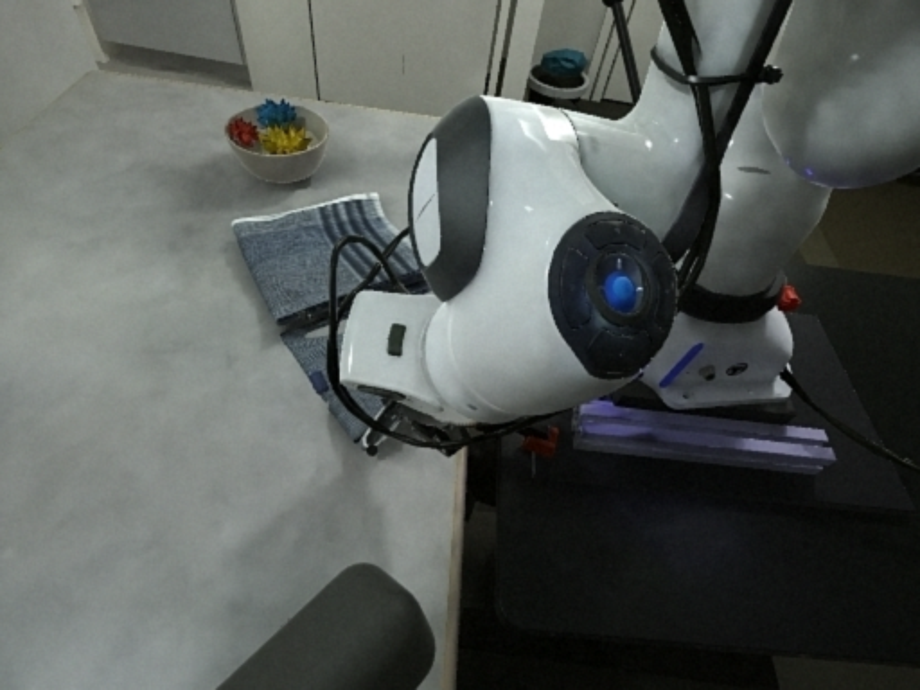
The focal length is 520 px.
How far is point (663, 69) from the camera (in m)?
0.280
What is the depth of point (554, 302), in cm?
20.7
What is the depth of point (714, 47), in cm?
25.9
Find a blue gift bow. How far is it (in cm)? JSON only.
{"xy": [270, 117], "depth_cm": 80.2}
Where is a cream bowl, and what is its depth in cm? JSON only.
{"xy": [284, 171], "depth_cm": 77.0}
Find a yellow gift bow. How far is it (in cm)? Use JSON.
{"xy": [291, 135], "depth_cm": 76.4}
